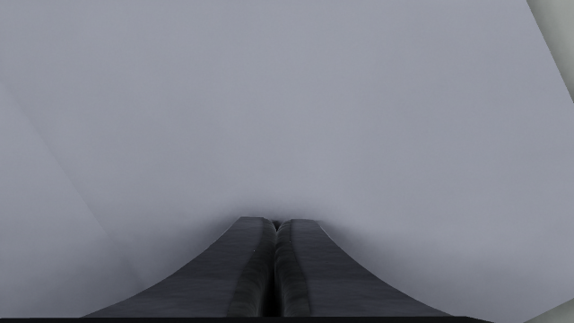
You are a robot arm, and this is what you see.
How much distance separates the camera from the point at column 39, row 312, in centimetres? 10.9 centimetres.
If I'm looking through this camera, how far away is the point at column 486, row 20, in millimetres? 101 millimetres.
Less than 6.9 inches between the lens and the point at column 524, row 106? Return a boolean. True
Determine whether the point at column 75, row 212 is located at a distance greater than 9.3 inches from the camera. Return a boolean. False
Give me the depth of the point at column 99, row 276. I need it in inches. 4.4 inches.
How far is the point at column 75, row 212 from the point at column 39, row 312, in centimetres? 1.8 centimetres.
